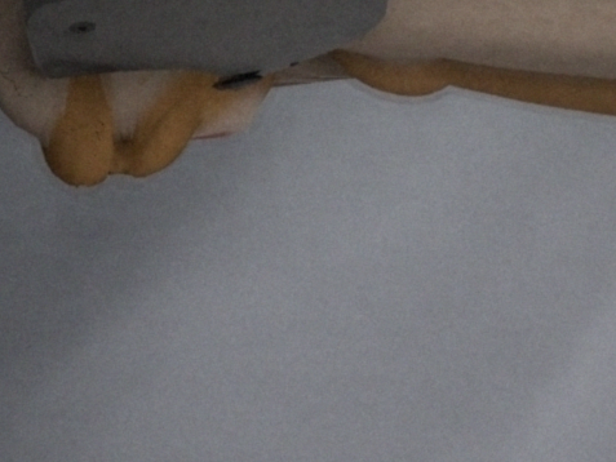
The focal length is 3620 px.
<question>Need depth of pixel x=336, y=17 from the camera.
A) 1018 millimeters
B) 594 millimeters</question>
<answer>B</answer>
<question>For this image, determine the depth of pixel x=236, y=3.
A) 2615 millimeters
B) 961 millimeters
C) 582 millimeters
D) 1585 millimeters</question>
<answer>C</answer>
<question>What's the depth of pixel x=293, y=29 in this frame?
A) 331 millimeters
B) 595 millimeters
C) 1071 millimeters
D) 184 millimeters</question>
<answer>B</answer>
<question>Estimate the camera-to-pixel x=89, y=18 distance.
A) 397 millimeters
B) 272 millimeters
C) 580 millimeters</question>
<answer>C</answer>
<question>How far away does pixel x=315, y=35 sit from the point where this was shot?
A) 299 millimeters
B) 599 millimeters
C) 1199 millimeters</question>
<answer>B</answer>
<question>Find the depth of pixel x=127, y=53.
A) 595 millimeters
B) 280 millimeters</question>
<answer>A</answer>
